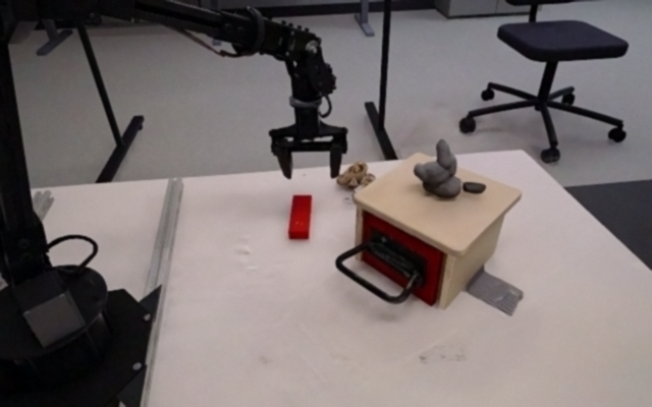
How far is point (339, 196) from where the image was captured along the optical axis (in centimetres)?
73.2

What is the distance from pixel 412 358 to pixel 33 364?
1.207ft

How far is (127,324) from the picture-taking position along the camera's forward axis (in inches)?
19.74

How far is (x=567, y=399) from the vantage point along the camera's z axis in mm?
445

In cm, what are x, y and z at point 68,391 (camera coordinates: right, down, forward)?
(-24.9, 18.2, 43.7)

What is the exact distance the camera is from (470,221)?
50.8cm

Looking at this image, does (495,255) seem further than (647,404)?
Yes

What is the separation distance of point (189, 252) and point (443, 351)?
359mm

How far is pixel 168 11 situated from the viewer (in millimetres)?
387

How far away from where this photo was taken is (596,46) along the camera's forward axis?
2022 millimetres

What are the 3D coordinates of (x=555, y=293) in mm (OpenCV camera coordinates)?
(283, 111, 556)

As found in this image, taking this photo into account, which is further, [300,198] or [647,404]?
[300,198]

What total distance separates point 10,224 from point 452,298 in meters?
0.457

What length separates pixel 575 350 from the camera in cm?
49.0

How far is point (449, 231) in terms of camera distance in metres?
0.494

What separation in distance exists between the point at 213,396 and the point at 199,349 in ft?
0.204

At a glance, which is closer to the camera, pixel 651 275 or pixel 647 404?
pixel 647 404
